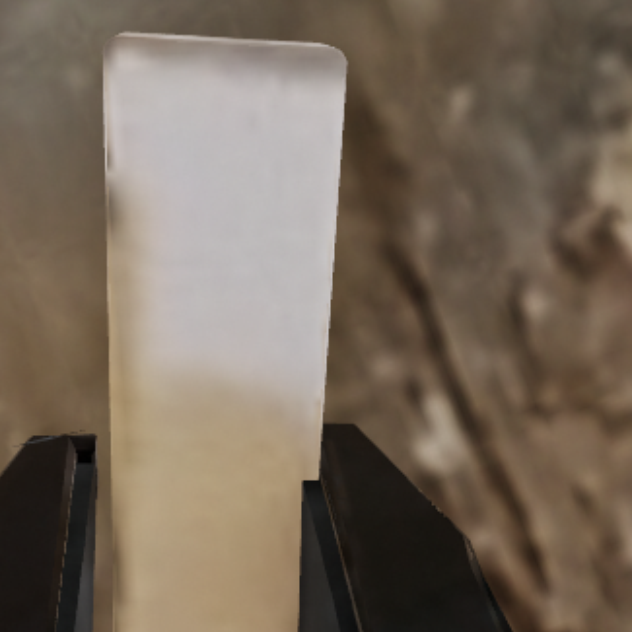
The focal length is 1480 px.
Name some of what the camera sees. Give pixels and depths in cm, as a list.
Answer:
- small wooden offcut [224,263]: 9.6 cm

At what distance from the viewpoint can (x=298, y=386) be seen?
9.7cm

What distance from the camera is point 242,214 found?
9.5cm

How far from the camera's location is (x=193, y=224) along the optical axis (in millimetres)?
96

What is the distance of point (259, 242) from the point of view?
0.096 metres

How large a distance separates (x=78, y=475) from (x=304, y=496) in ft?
0.051

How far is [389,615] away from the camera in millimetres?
79

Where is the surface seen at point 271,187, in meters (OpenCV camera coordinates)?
(-0.003, -0.008, 0.095)

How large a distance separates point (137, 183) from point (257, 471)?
2.1 cm

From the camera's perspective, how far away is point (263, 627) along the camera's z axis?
0.100m

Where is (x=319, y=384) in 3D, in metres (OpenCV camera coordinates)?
(0.000, 0.004, 0.097)

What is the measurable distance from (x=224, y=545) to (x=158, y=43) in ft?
0.110

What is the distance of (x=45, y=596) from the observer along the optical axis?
0.082 meters

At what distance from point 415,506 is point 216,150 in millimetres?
26

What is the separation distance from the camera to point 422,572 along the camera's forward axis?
8.4 centimetres
